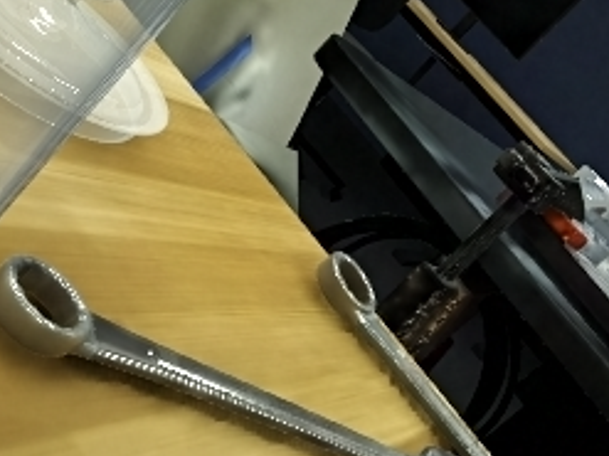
(1) What distance is the surface at 232,319 from the camera at, in centimeters? Tell me briefly.
Solution: 24.1 centimetres.
(2) In this photo, does the surface at 161,151 lie less than 70 centimetres from the point the shot was taken from? Answer yes or no.
Solution: yes
(3) What's the range from the camera to the surface at 245,158, in centimeters? Tell me briefly.
Solution: Approximately 35.7 centimetres.
(4) Camera-to-surface at 568,181 range, in centimeters? Tell me briefly.
Solution: Looks like 46.9 centimetres.
(5) What's the z-distance of the surface at 198,129 from the camera, in centimeters? Tell me briefly.
Solution: About 34.2 centimetres.
(6) How far away does the surface at 553,452 sit from the point where this was shot, in centimeters? Tell me briefly.
Solution: Maybe 53.0 centimetres.
(7) What is the Euclidean distance between the surface at 33,311 and the surface at 553,452, in centimeters? Tell me briefly.
Solution: They're about 44.1 centimetres apart.
(8) Give me the depth of the surface at 33,311. [centimeters] Tell me briefly.
Solution: Depth: 16.2 centimetres.
